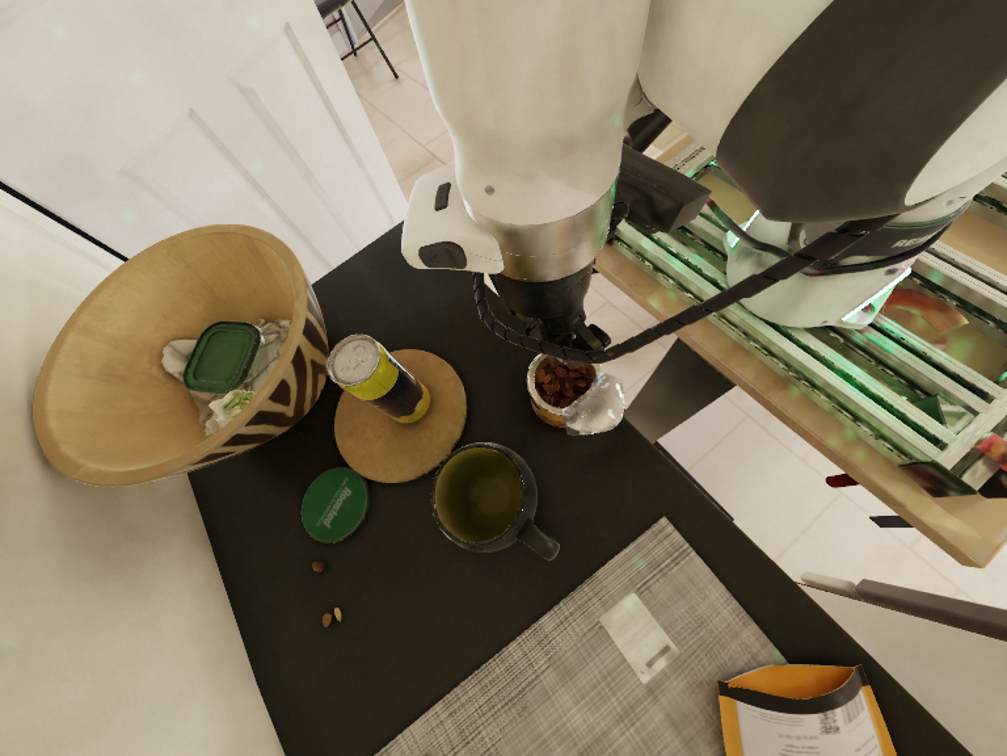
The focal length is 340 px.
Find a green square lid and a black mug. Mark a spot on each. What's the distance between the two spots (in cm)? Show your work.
Green square lid: pixel (224, 361), depth ≈ 43.1 cm
Black mug: pixel (493, 482), depth ≈ 40.5 cm
Difference across the image ≈ 36.9 cm
Depth difference = 43.1 - 40.5 = 2.6 cm
Distance = sqrt(difference across the image^2 + depth difference^2) = sqrt(36.9^2 + 2.6^2) = 37.0 cm
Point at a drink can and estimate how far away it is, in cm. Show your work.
Pixel: (391, 379)
Opposite edges: (364, 401), (395, 358)
Span in the image = sqrt((395 - 364)^2 + (401 - 358)^2) = 53 px
Physical span ≈ 5.4 cm
Depth = focal length * physical span / span in the image = 340 * 5.4 / 53 = 34.6 cm
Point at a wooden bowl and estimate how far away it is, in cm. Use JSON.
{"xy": [100, 383], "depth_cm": 40.7}
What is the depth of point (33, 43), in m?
0.537
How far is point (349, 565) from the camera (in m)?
0.402
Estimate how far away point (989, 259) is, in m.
0.438
